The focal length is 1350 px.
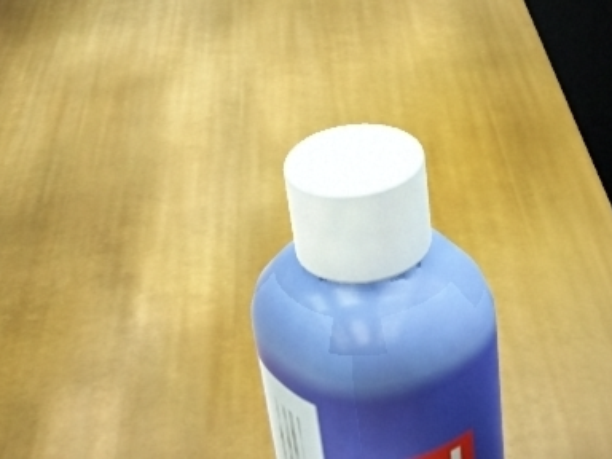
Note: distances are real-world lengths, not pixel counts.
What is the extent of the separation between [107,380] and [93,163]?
16.3 centimetres

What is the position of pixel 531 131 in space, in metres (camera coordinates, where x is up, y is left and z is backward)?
(0.043, -0.098, -0.587)

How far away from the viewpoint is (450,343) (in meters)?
0.255

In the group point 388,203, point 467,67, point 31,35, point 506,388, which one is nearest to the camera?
point 388,203

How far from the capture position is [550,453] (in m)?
0.416

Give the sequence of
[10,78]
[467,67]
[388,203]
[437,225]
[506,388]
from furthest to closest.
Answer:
1. [10,78]
2. [467,67]
3. [437,225]
4. [506,388]
5. [388,203]

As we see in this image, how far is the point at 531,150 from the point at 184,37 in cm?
22.8

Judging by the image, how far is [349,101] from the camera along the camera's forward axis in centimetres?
63.2

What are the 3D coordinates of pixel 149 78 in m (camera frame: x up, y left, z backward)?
(0.076, 0.079, -0.680)

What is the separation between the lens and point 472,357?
25.9 centimetres

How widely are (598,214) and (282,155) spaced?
0.145 metres

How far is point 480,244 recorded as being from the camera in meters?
0.517

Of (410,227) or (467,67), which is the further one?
(467,67)

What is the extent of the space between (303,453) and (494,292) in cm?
23.0

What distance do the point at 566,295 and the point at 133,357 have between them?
6.16 inches

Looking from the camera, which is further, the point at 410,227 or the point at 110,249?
the point at 110,249

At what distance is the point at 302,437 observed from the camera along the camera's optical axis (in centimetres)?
27.0

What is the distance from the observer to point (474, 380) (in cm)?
26.2

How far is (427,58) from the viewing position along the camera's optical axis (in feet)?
2.169

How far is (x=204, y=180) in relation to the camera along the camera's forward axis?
0.585 m

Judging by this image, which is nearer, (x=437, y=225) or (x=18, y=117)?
(x=437, y=225)

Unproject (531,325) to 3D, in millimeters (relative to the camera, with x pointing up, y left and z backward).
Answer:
(-34, -78, -471)

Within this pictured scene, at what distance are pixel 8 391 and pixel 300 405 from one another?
23.7 centimetres
